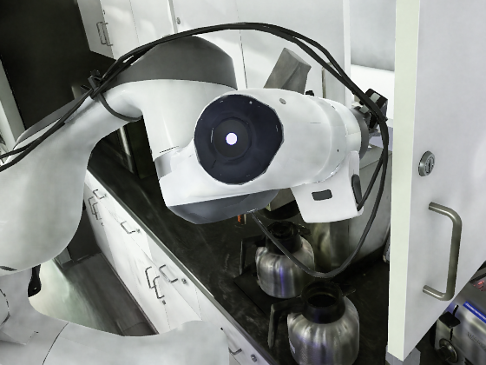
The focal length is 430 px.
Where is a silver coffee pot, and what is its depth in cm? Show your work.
Position in the image: (317, 341)
Endpoints: (269, 322), (359, 322)
Apparent size = 359 - 269 = 90 px
True size ~ 19.9 cm
Depth = focal length * true size / apparent size = 430 * 19.9 / 90 = 95.1 cm
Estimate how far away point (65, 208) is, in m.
0.468
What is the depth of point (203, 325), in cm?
68.8
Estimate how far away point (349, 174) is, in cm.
42.3
